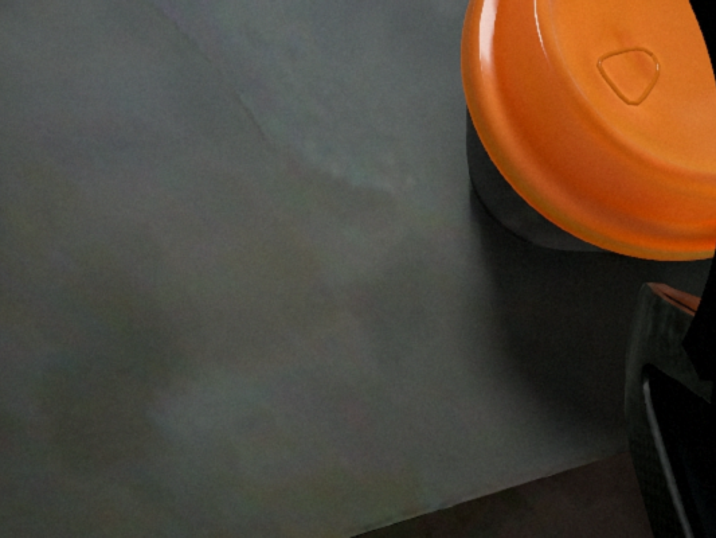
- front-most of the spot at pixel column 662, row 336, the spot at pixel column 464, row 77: the spot at pixel column 662, row 336
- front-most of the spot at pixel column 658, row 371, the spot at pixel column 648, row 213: the spot at pixel column 658, row 371
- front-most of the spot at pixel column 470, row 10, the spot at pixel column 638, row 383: the spot at pixel column 638, row 383
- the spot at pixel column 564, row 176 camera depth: 0.161 m
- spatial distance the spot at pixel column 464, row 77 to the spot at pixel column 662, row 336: 0.089 m
